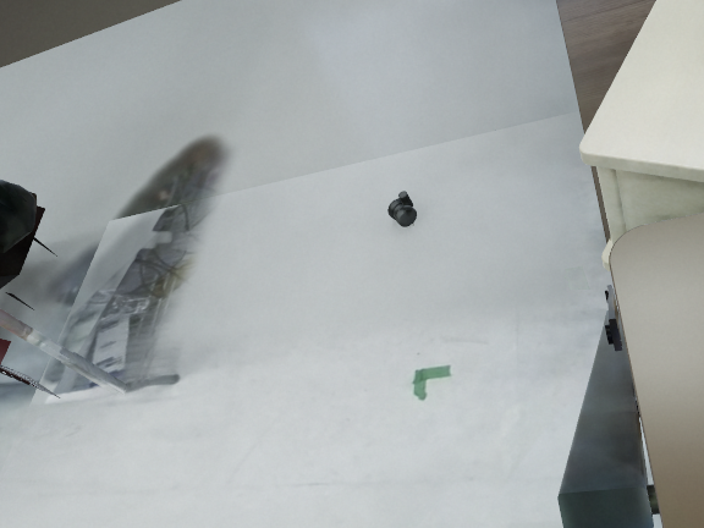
| 3D dist the surface at (328, 22) to the surface at (111, 227) | 3 feet. |
| measured distance the surface at (89, 428) to the surface at (278, 104) | 4 feet. |
| measured depth of the surface at (278, 104) | 7 feet. |
